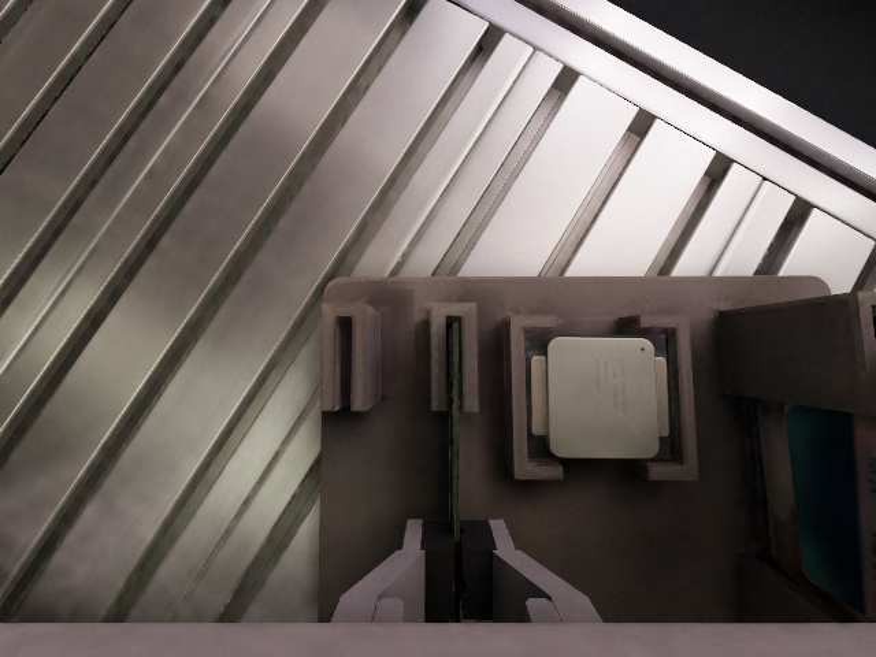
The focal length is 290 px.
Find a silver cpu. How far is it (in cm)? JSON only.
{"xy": [627, 408], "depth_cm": 10.3}
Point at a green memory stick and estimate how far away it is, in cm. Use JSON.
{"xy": [456, 513], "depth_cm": 8.5}
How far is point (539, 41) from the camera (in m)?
0.137
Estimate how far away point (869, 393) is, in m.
0.079
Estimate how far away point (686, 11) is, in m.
1.044
